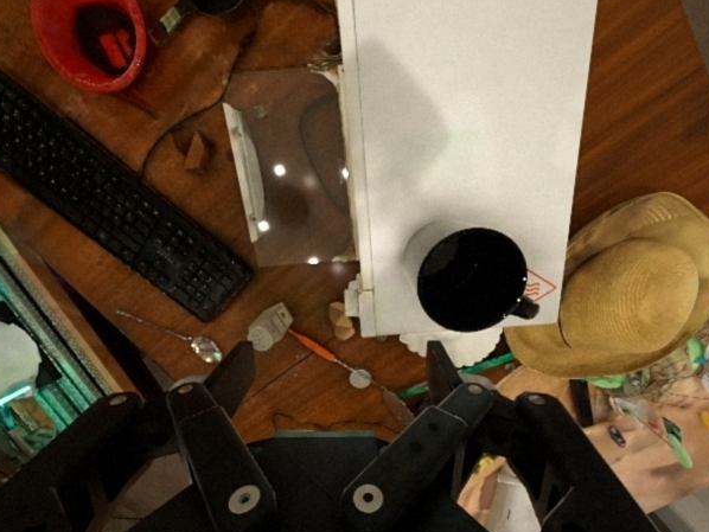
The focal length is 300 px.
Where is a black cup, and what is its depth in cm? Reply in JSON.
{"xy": [472, 262], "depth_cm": 31.4}
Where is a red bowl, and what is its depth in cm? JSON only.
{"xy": [101, 39], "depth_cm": 43.8}
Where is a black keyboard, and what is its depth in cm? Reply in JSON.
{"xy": [186, 254], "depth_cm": 50.8}
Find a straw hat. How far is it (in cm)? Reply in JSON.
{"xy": [652, 263], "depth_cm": 39.3}
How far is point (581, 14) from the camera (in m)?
0.256
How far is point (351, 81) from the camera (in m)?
0.271
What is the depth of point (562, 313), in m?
0.464
